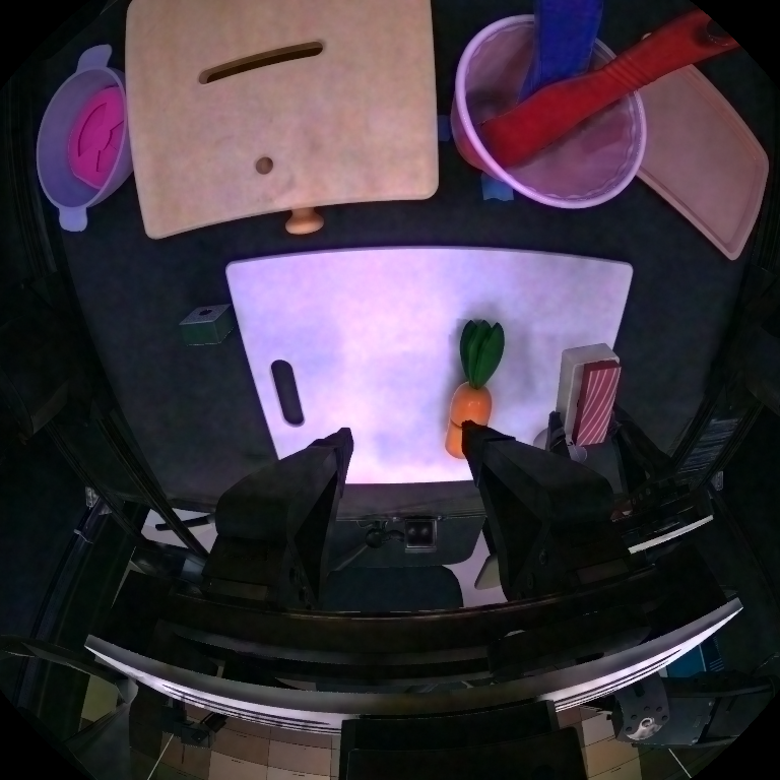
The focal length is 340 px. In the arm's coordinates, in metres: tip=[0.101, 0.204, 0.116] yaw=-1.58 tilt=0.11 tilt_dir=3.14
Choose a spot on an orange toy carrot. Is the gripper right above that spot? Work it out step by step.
Orange toy carrot: pixel (473, 347)
Spot straight below the gripper: (399, 306)
Offset right in the picture ≈ 0.060 m
Offset up in the picture ≈ -0.027 m
Picture right, in the arm's axes = (cos(yaw), sin(yaw)) = (cos(-1.58), sin(-1.58)) = (-0.009, -1.000)
Picture up, in the arm's axes = (-sin(yaw), cos(yaw)) = (1.000, -0.009)
Move = offset right * picture right + offset up * picture up = 0.060 * (-0.009, -1.000) + (-0.027) * (1.000, -0.009) = (-0.028, -0.060) m
Target = tip + move = (0.101, 0.204) + (-0.028, -0.060) = (0.073, 0.144) m
Distance to move = sqrt((-0.028)^2 + (-0.060)^2) = 0.066 m
Lined up (within 0.02 m)? 0.066 >= 0.02, so no
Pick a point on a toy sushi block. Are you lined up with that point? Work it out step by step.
Toy sushi block: pixel (573, 367)
Spot straight below the gripper: (399, 306)
Offset right in the picture ≈ 0.110 m
Offset up in the picture ≈ -0.001 m
Picture right, in the arm's axes = (cos(yaw), sin(yaw)) = (cos(-1.58), sin(-1.58)) = (-0.009, -1.000)
Picture up, in the arm's axes = (-sin(yaw), cos(yaw)) = (1.000, -0.009)
Move = offset right * picture right + offset up * picture up = 0.110 * (-0.009, -1.000) + (-0.001) * (1.000, -0.009) = (-0.002, -0.110) m
Target = tip + move = (0.101, 0.204) + (-0.002, -0.110) = (0.099, 0.094) m
Distance to move = sqrt((-0.002)^2 + (-0.110)^2) = 0.110 m
Lined up (within 0.02 m)? 0.110 >= 0.02, so no
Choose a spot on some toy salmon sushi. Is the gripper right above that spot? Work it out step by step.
Toy salmon sushi: pixel (596, 428)
Spot straight below the gripper: (399, 306)
Offset right in the picture ≈ 0.139 m
Offset up in the picture ≈ -0.045 m
Picture right, in the arm's axes = (cos(yaw), sin(yaw)) = (cos(-1.58), sin(-1.58)) = (-0.009, -1.000)
Picture up, in the arm's axes = (-sin(yaw), cos(yaw)) = (1.000, -0.009)
Move = offset right * picture right + offset up * picture up = 0.139 * (-0.009, -1.000) + (-0.045) * (1.000, -0.009) = (-0.046, -0.139) m
Target = tip + move = (0.101, 0.204) + (-0.046, -0.139) = (0.055, 0.065) m
Distance to move = sqrt((-0.046)^2 + (-0.139)^2) = 0.146 m
Lined up (within 0.02 m)? 0.146 >= 0.02, so no
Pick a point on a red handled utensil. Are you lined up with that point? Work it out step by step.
Red handled utensil: pixel (585, 94)
Spot straight below the gripper: (399, 306)
Offset right in the picture ≈ 0.093 m
Offset up in the picture ≈ 0.160 m
Picture right, in the arm's axes = (cos(yaw), sin(yaw)) = (cos(-1.58), sin(-1.58)) = (-0.009, -1.000)
Picture up, in the arm's axes = (-sin(yaw), cos(yaw)) = (1.000, -0.009)
Move = offset right * picture right + offset up * picture up = 0.093 * (-0.009, -1.000) + 0.160 * (1.000, -0.009) = (0.159, -0.094) m
Target = tip + move = (0.101, 0.204) + (0.159, -0.094) = (0.260, 0.110) m
Distance to move = sqrt(0.159^2 + (-0.094)^2) = 0.185 m
Lined up (within 0.02 m)? 0.185 >= 0.02, so no
